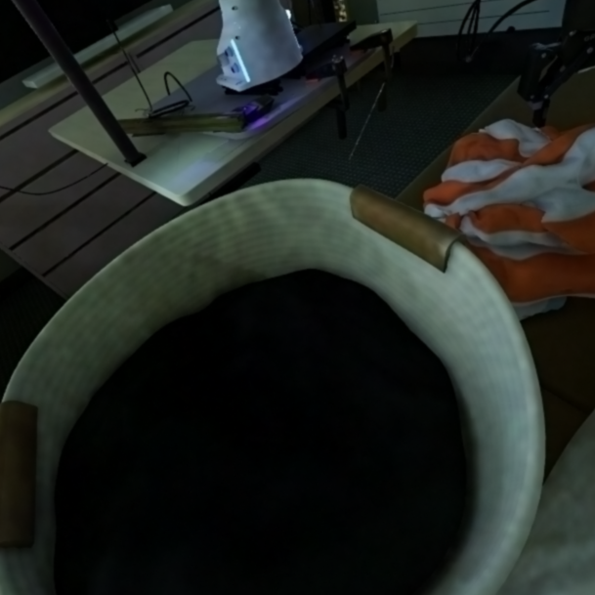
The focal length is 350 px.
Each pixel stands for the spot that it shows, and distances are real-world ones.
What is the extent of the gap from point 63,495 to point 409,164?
1.767 m

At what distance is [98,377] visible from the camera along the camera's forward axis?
402 mm

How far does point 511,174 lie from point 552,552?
0.541 meters

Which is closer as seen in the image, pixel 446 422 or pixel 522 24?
pixel 446 422

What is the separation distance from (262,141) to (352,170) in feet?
4.061

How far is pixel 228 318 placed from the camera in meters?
0.417

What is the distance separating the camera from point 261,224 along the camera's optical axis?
41.8cm

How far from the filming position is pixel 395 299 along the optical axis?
1.282ft

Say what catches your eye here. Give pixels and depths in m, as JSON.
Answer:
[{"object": "black cloth", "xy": [231, 504], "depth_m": 0.227}]

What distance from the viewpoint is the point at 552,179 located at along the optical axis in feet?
1.836

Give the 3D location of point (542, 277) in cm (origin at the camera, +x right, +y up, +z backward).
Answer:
(38.1, 3.0, -54.9)

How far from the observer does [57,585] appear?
229 millimetres

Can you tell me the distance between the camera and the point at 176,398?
0.307 m

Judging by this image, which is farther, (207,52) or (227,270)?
(207,52)

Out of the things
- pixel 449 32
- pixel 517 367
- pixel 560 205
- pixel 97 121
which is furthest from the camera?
pixel 449 32

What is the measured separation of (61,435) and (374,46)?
2.827 ft

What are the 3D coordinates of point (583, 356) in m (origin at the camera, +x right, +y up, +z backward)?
(0.454, -0.093, -0.561)

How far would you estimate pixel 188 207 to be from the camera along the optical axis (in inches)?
79.79
